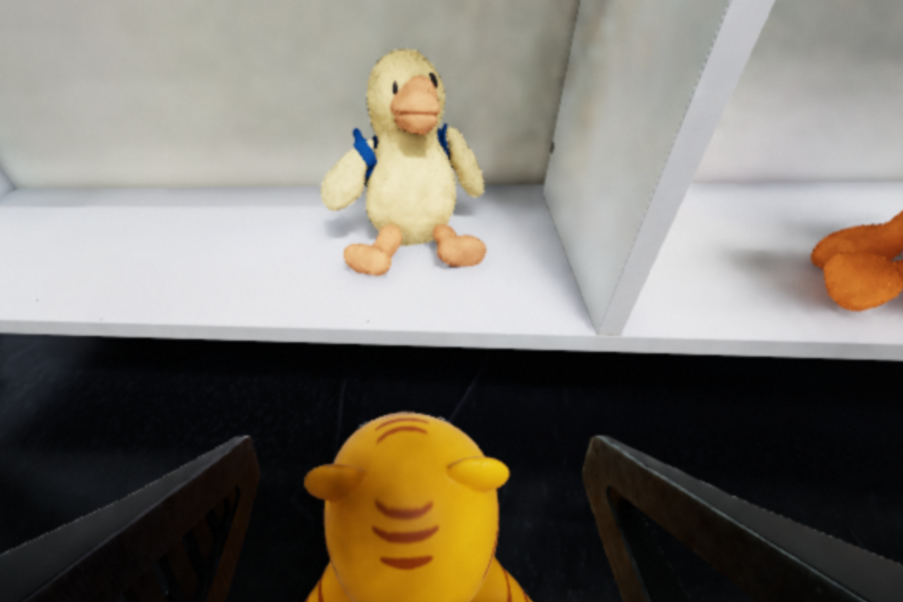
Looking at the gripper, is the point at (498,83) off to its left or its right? right
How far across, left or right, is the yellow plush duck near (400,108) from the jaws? left by 7 mm
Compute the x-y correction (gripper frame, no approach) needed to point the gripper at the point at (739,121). right by 257 mm, up by 91 mm
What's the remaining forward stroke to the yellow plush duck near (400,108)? 175 mm
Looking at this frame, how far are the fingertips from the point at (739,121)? 386 mm
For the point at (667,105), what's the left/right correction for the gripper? right by 94 mm
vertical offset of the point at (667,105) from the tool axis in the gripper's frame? up by 84 mm
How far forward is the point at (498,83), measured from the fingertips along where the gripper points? 283 mm
